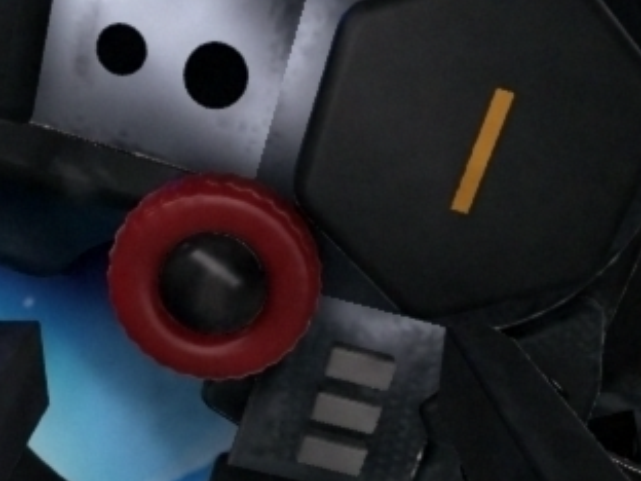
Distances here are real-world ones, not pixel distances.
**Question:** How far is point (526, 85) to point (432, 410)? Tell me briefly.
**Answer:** Just about 2.6 inches.

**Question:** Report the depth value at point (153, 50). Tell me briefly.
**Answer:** About 4.1 inches from the camera.

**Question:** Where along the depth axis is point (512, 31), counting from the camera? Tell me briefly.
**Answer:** 4.1 inches from the camera.

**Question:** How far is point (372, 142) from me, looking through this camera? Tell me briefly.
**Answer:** Looks like 4.2 inches.

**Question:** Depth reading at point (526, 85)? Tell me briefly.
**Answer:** It's 4.2 inches away.

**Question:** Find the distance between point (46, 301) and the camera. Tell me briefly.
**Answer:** 9.1 inches or so.

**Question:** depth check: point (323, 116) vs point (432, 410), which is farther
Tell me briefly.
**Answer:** It would be point (432, 410).

